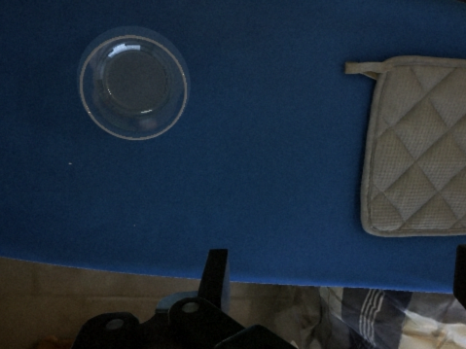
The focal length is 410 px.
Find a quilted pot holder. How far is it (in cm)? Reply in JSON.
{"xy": [441, 172], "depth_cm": 47.3}
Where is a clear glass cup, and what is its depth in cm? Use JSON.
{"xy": [133, 82], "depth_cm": 37.0}
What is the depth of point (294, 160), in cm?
43.9
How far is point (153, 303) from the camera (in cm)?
152.3
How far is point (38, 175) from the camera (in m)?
0.383
